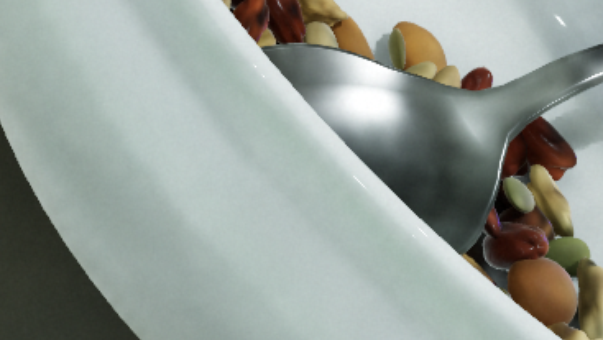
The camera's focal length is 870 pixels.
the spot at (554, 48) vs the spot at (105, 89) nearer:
spot at (105, 89)
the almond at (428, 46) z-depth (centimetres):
19
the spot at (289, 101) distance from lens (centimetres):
6
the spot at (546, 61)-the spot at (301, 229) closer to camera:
spot at (301, 229)
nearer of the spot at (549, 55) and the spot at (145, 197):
spot at (145, 197)
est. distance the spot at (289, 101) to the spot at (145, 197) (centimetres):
2
